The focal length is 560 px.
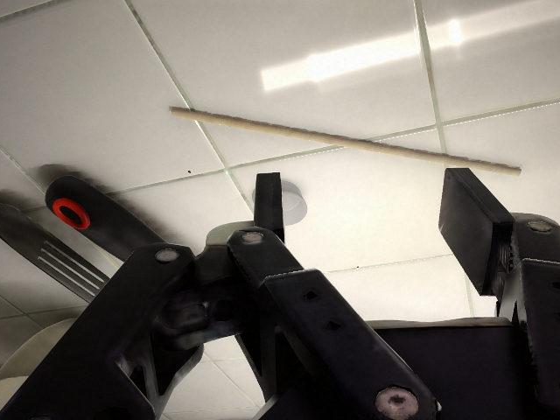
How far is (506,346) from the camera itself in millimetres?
95

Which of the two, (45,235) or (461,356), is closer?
(461,356)

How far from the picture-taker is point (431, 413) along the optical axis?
0.238ft

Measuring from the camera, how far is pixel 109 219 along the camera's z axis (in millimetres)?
315

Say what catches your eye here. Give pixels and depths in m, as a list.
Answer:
- black slotted spatula [20,238]: 0.346 m
- black handled utensil [86,212]: 0.310 m
- wooden skewer [227,122]: 0.273 m

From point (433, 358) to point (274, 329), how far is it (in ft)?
0.092

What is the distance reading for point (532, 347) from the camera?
84mm

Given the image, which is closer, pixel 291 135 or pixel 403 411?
pixel 403 411

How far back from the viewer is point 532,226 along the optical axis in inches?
4.93

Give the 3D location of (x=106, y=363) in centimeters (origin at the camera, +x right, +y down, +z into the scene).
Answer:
(-2.8, 2.4, 8.9)

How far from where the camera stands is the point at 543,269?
0.103 metres

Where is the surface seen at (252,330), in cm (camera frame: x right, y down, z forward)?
(-0.6, 2.7, 12.7)

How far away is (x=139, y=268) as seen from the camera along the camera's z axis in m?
0.114

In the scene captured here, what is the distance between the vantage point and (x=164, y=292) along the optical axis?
10.9 cm

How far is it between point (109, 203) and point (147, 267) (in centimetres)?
21.3

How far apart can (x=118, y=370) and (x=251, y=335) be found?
4.5 centimetres

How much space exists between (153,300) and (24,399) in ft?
0.094

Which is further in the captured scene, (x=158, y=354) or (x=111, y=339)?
(x=158, y=354)
